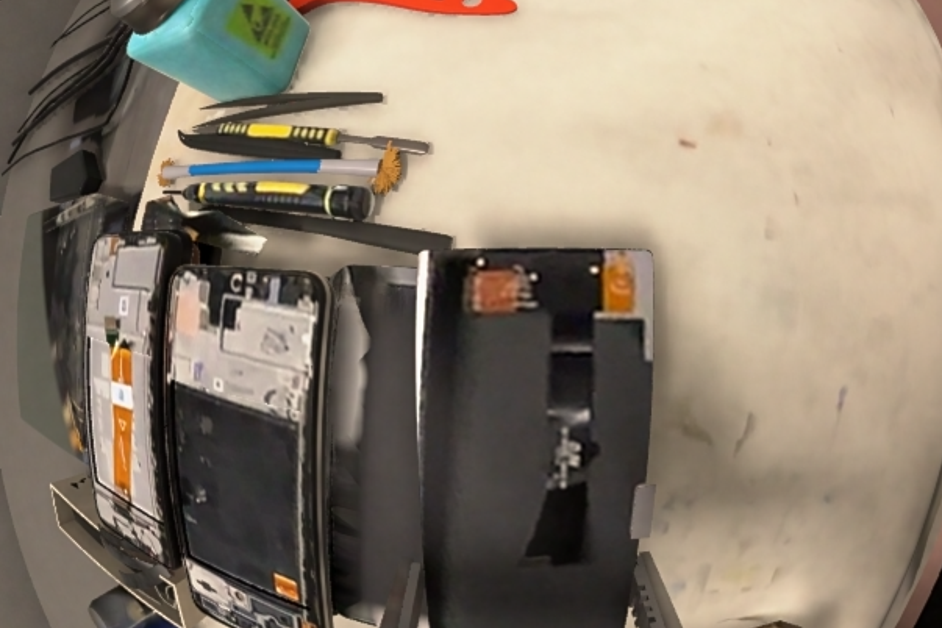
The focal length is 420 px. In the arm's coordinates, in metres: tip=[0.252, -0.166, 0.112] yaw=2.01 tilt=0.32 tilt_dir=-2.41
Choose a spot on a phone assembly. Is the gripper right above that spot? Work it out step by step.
Phone assembly: pixel (216, 436)
Going straight down, the gripper lands at: (530, 520)
Error right in the picture ≈ -0.113 m
Error up in the picture ≈ 0.038 m
Picture right, in the arm's axes = (cos(yaw), sin(yaw)) = (cos(2.01), sin(2.01)) = (-0.425, 0.905)
Picture up, in the arm's axes = (-sin(yaw), cos(yaw)) = (-0.905, -0.425)
Move = error right × picture right + error up × picture up = -0.113 × (-0.425, 0.905) + 0.038 × (-0.905, -0.425) = (0.014, -0.118) m
Goal = tip + move = (0.252, -0.166) + (0.014, -0.118) = (0.266, -0.284) m
Length of the move = √(0.014² + (-0.118)²) = 0.119 m
Lined up (within 0.02 m)? 0.119 ≥ 0.02, so no
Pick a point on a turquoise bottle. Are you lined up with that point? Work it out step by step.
Turquoise bottle: pixel (213, 38)
Going straight down, the gripper lands at: (530, 520)
Error right in the picture ≈ -0.118 m
Error up in the picture ≈ 0.190 m
Picture right, in the arm's axes = (cos(yaw), sin(yaw)) = (cos(2.01), sin(2.01)) = (-0.425, 0.905)
Picture up, in the arm's axes = (-sin(yaw), cos(yaw)) = (-0.905, -0.425)
Move = error right × picture right + error up × picture up = -0.118 × (-0.425, 0.905) + 0.190 × (-0.905, -0.425) = (-0.122, -0.188) m
Goal = tip + move = (0.252, -0.166) + (-0.122, -0.188) = (0.130, -0.354) m
Length of the move = √((-0.122)² + (-0.188)²) = 0.224 m
Lined up (within 0.02 m)? 0.224 ≥ 0.02, so no
